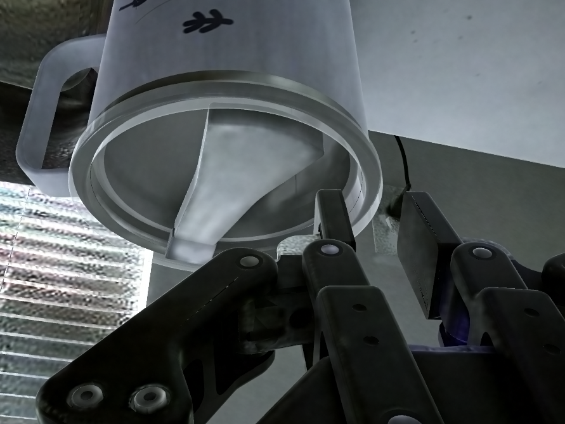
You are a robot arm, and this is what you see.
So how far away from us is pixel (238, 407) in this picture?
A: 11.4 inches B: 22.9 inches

B

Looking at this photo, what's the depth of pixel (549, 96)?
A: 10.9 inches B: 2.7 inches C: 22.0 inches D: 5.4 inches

A

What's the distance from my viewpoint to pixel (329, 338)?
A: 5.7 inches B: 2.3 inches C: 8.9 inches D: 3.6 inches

D

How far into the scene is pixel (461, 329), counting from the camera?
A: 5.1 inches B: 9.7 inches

A

